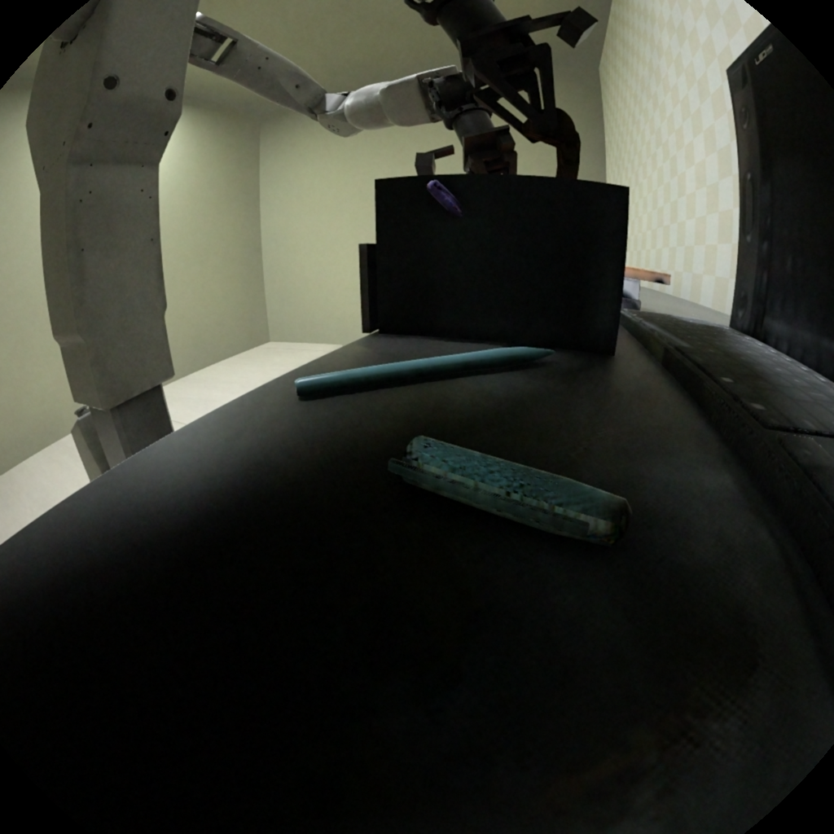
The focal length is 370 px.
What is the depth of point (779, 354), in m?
0.17
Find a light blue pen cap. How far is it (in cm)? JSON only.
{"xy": [537, 493], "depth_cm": 6.6}
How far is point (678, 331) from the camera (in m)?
0.22
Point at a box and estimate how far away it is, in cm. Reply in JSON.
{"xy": [490, 261], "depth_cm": 20.0}
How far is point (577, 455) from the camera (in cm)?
9.7
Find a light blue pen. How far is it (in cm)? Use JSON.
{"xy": [483, 362], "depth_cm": 16.2}
